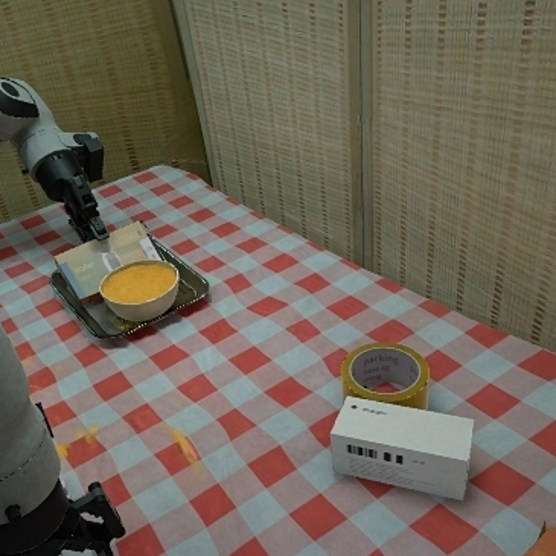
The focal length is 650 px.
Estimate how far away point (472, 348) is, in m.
0.87
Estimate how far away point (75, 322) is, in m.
1.01
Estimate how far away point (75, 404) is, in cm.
86.2
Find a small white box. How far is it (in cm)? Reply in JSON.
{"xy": [364, 440], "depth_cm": 67.9}
